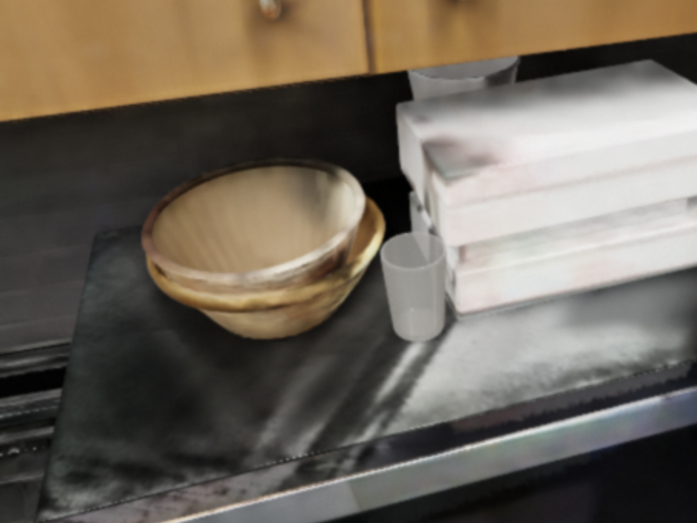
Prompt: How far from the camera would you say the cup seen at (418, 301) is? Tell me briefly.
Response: 46.9 cm from the camera.

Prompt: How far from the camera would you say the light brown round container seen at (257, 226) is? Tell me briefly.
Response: 57.0 cm from the camera.

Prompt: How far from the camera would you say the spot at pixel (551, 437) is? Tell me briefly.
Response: 42.4 cm from the camera.

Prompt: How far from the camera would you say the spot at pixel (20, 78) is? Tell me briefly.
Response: 40.4 cm from the camera.

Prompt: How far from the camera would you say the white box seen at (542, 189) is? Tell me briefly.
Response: 45.6 cm from the camera.

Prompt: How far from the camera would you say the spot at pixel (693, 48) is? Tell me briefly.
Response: 74.8 cm from the camera.

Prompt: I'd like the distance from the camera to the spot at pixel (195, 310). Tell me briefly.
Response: Its depth is about 55.9 cm.

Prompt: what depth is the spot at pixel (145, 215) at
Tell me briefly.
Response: About 79.3 cm from the camera.

